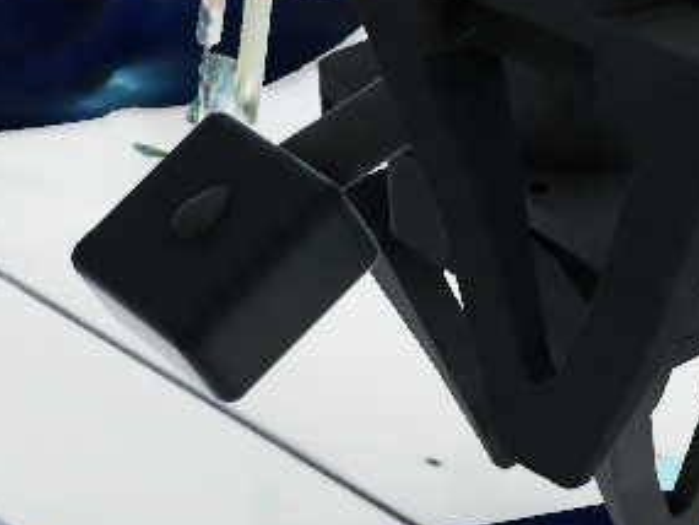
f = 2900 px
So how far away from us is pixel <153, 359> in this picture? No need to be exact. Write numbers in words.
Sixty-nine centimetres.

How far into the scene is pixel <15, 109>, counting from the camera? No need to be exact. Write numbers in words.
Eighty-two centimetres.

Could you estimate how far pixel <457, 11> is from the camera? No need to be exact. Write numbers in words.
Thirty-eight centimetres.

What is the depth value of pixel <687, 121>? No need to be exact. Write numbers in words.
Thirty-five centimetres.

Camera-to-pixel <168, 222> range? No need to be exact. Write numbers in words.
Fifty-three centimetres.

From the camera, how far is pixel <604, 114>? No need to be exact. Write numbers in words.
Thirty-six centimetres.

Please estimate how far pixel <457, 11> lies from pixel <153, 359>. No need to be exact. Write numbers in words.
Thirty-three centimetres.

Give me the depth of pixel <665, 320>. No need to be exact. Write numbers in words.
Thirty-seven centimetres.

